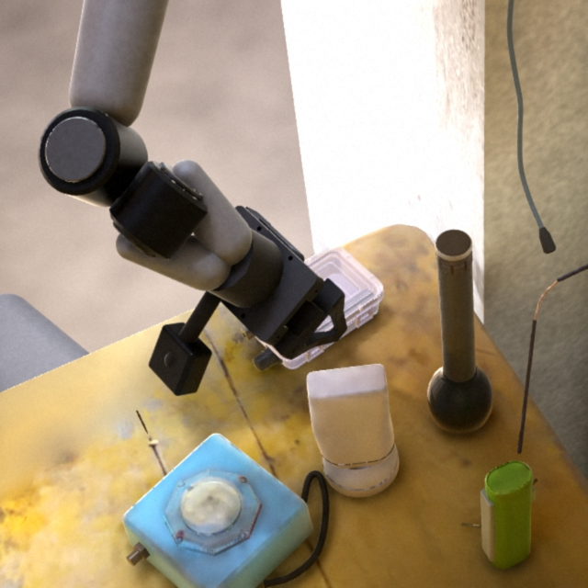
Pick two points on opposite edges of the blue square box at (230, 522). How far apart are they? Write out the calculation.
Real size ≈ 13.6 cm
Edges: (148, 491), (319, 555)
Apparent size = √((319 - 148)² + (555 - 491)²) = 183 px
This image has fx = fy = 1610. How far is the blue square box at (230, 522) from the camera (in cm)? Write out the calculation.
Depth = focal length · real size / apparent size = 1610 · 13.6 / 183 = 119.7 cm
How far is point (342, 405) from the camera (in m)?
1.14
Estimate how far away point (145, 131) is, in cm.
257.4
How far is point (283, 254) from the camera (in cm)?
122.3
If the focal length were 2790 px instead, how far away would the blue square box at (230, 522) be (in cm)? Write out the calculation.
Depth = focal length · real size / apparent size = 2790 · 13.6 / 183 = 207.3 cm
